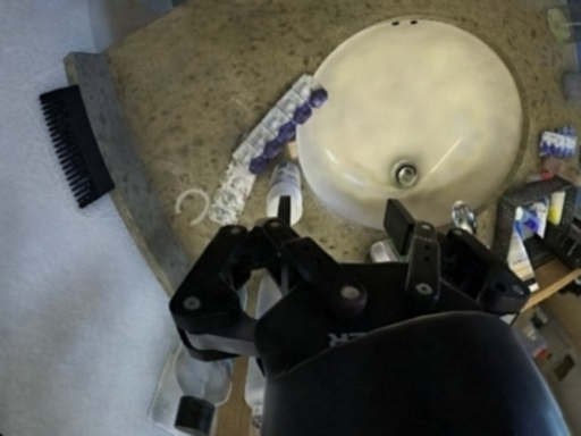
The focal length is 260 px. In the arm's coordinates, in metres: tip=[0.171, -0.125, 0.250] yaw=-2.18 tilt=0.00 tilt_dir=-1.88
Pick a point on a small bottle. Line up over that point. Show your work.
Small bottle: pixel (279, 172)
Where the gripper would land: (311, 139)
Offset right in the image ≈ -0.046 m
Offset up in the image ≈ -0.016 m
Image right, in the arm's axes = (cos(yaw), sin(yaw)) = (cos(-2.18), sin(-2.18)) = (-0.572, -0.820)
Image up, in the arm's axes = (-sin(yaw), cos(yaw)) = (0.820, -0.572)
Move = offset right × image right + offset up × image up = -0.046 × (-0.572, -0.820) + (-0.016) × (0.820, -0.572) = (0.013, 0.047) m
Goal = tip + move = (0.171, -0.125) + (0.013, 0.047) = (0.184, -0.078) m
Length of the move = √(0.013² + 0.047²) = 0.049 m
Lined up to begin with (within 0.02 m)? 0.049 ≥ 0.02, so no
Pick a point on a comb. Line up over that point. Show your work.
Comb: pixel (97, 173)
Where the gripper would land: (311, 139)
Offset right in the image ≈ -0.268 m
Offset up in the image ≈ 0.003 m
Image right, in the arm's axes = (cos(yaw), sin(yaw)) = (cos(-2.18), sin(-2.18)) = (-0.572, -0.820)
Image up, in the arm's axes = (-sin(yaw), cos(yaw)) = (0.820, -0.572)
Move = offset right × image right + offset up × image up = -0.268 × (-0.572, -0.820) + 0.003 × (0.820, -0.572) = (0.156, 0.218) m
Goal = tip + move = (0.171, -0.125) + (0.156, 0.218) = (0.327, 0.093) m
Length of the move = √(0.156² + 0.218²) = 0.268 m
Lined up to begin with (within 0.02 m)? 0.268 ≥ 0.02, so no
